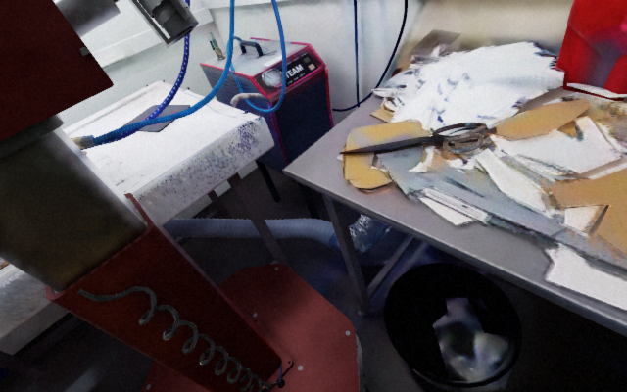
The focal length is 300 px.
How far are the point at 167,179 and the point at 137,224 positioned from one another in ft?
0.964

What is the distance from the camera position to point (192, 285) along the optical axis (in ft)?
1.522

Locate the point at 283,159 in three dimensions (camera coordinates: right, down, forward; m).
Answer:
(-0.116, -0.143, 1.156)

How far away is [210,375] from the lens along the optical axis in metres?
0.569

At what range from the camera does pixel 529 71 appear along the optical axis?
0.642m

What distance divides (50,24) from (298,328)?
0.765m

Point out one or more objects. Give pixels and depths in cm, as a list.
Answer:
- white scrap sheet (593, 146): 50.0 cm
- white strip scrap (473, 211): 48.2 cm
- grey card (406, 173): 58.2 cm
- rubbish (458, 326): 84.1 cm
- tan oval card (566, 111): 57.2 cm

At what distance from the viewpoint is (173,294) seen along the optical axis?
447mm

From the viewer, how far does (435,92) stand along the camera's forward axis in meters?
0.711

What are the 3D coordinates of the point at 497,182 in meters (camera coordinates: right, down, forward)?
(0.309, -0.022, 0.500)

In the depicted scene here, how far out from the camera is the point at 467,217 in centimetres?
47.9

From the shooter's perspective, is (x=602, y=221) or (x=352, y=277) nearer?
(x=602, y=221)

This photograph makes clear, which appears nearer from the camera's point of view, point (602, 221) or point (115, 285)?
point (115, 285)

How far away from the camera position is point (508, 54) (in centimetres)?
67.4

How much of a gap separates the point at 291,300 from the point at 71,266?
23.77 inches

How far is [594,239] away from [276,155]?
966 mm

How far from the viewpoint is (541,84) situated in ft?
2.039

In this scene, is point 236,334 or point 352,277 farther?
point 352,277
